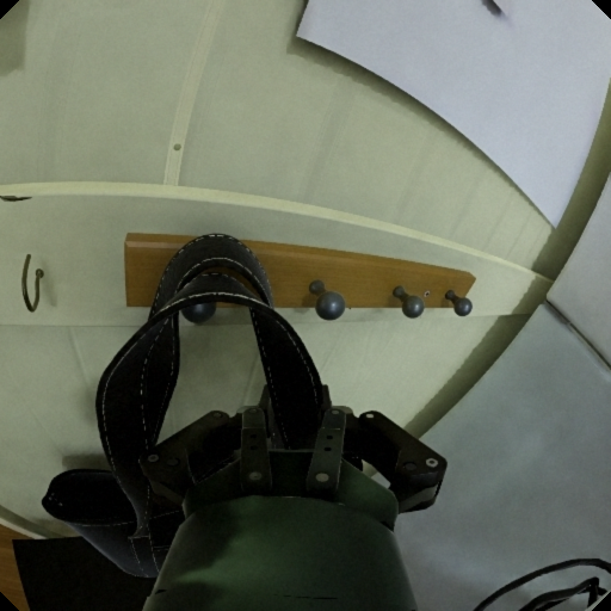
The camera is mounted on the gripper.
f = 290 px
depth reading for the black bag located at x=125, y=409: 0.122 m.
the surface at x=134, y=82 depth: 0.096 m.
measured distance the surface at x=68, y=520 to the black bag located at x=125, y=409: 0.235 m.
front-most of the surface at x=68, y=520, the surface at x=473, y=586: The surface at x=68, y=520.
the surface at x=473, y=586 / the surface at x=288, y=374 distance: 0.793 m.
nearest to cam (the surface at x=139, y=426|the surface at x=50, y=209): The surface at x=50, y=209.
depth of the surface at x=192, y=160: 0.138 m.
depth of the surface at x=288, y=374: 0.149 m.
